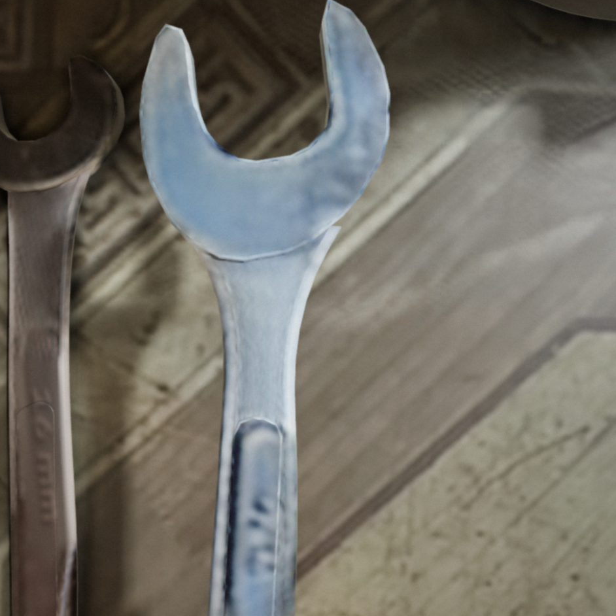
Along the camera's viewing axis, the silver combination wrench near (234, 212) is 8.2 cm out.
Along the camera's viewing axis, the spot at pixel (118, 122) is 15.5 cm out.
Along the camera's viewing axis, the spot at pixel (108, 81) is 15.2 cm out.
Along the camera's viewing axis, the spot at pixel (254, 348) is 8.4 cm out.
